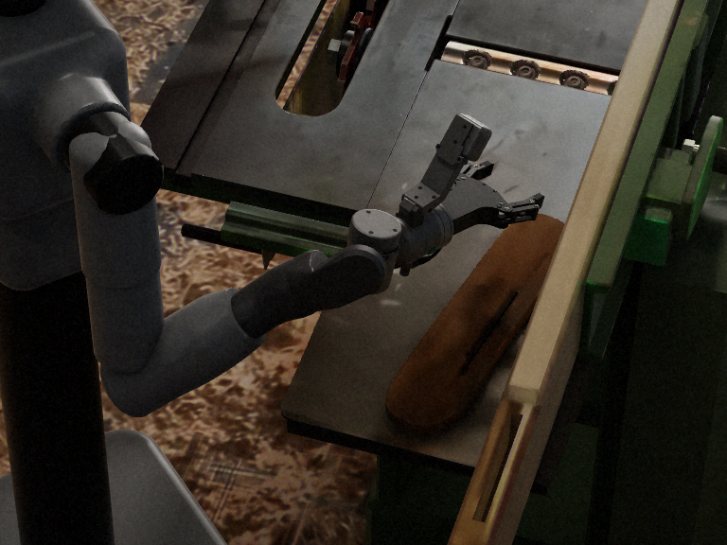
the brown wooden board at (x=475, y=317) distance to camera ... 307 cm
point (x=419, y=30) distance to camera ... 347 cm
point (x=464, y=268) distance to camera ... 315 cm
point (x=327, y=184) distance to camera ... 325 cm
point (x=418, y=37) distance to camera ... 346 cm
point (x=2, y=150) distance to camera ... 286 cm
